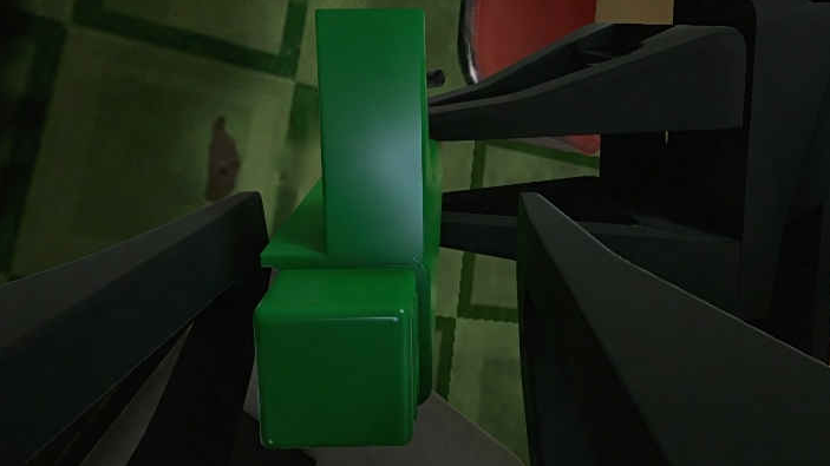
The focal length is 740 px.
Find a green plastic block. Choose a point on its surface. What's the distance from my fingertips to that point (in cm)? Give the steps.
Where the fingertips would meet: at (392, 227), depth ≈ 11.3 cm
Green plastic block: at (374, 322), depth ≈ 7.3 cm
Ahead = object depth - fingertip depth = 7.3 - 11.3 = -4.0 cm
Right of the fingertips ≈ 0.3 cm
Down from the fingertips ≈ 0.5 cm
Total distance = √(ahead² + right² + down²) = √((-4.0)² + 0.3² + 0.5²) = 4.0 cm
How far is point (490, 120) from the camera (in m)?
0.155
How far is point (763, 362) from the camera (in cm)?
5.1
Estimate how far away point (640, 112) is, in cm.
15.2
